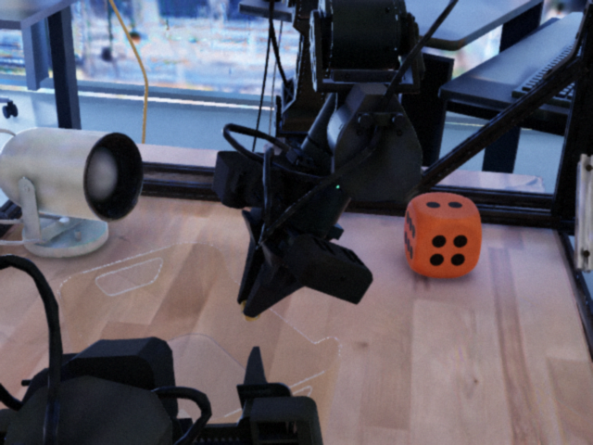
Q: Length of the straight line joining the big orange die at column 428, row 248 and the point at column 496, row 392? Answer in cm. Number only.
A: 21.7
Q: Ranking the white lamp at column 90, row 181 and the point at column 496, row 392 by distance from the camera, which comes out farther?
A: white lamp at column 90, row 181
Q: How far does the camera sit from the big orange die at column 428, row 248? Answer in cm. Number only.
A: 99.9
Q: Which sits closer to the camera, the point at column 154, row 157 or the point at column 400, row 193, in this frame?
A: point at column 400, row 193
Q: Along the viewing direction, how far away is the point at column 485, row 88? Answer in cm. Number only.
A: 147.9
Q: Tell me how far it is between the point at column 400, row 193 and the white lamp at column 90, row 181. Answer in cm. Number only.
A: 51.1
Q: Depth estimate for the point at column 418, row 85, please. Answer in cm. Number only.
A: 62.2
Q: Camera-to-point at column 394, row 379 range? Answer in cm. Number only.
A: 84.8
